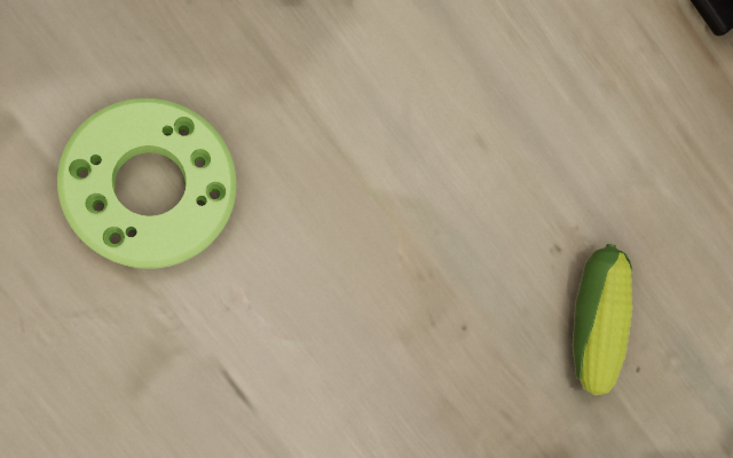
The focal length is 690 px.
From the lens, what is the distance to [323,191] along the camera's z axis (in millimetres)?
408

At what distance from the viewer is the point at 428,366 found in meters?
0.416

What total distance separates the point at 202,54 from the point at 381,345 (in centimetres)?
19.8

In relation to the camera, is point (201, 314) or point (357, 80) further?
point (357, 80)

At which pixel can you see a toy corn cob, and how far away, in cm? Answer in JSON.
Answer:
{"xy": [612, 322], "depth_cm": 41.5}

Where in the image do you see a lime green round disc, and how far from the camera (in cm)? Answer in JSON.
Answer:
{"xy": [181, 233], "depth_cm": 36.5}

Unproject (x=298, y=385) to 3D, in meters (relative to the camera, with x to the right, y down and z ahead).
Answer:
(-0.039, 0.089, 0.394)

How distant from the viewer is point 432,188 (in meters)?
0.427

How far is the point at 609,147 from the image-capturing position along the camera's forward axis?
46.4 centimetres

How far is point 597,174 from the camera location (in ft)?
1.508

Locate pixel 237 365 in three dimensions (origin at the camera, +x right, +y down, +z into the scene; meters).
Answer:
(-0.072, 0.076, 0.386)

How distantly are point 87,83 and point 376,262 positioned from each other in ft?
0.624

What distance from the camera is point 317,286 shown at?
15.83 inches

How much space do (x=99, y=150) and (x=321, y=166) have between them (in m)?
0.123

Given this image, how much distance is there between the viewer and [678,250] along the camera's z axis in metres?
0.472

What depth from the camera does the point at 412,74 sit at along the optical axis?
0.430m

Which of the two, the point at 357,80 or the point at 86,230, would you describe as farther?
the point at 357,80

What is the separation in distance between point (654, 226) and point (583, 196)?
5.7 centimetres

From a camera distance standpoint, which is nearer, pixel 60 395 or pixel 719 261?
pixel 60 395
